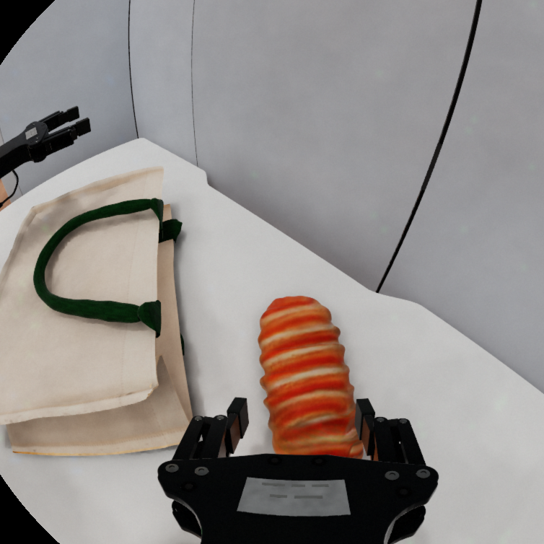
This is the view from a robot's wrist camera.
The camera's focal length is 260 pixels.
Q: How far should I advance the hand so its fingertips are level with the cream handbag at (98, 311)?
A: 0.9 centimetres
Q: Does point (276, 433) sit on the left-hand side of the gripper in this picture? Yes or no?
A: yes
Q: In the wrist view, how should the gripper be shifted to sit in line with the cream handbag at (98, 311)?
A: left: 14.4 centimetres / up: 5.0 centimetres
